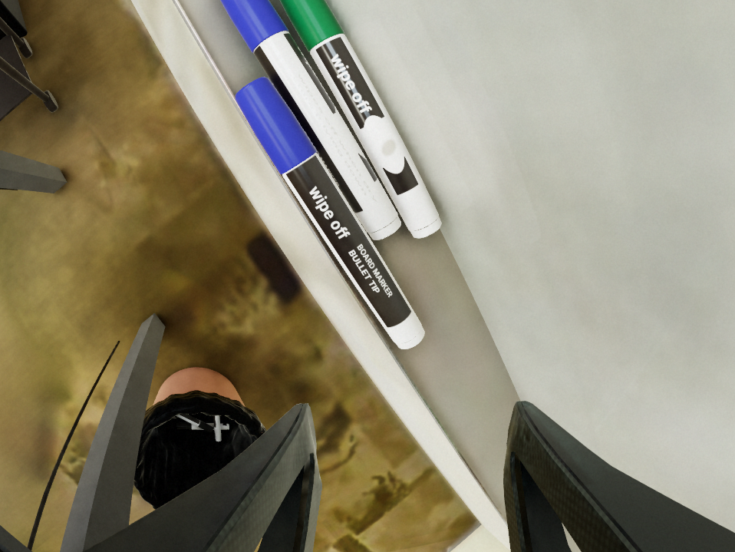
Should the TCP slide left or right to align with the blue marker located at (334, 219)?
left
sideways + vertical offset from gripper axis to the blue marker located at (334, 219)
left by 1.1 inches; up by 0.9 inches
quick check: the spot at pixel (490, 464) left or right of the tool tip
right
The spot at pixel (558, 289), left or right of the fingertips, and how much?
right by 2.5 inches
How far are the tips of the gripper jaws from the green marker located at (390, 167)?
4.6 inches
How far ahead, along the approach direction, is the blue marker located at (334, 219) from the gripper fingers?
3.5 inches
